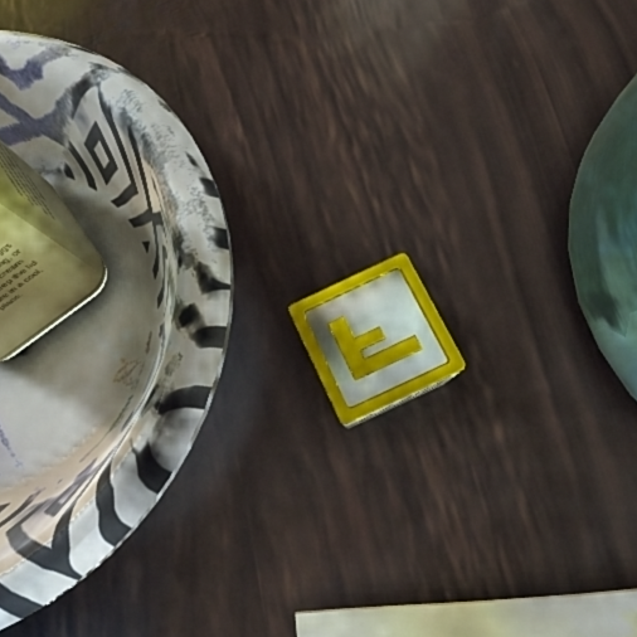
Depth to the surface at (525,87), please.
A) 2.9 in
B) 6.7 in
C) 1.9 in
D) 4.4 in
B) 6.7 in
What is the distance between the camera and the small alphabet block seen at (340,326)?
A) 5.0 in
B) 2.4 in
A) 5.0 in
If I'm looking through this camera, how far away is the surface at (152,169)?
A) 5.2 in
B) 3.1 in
A) 5.2 in
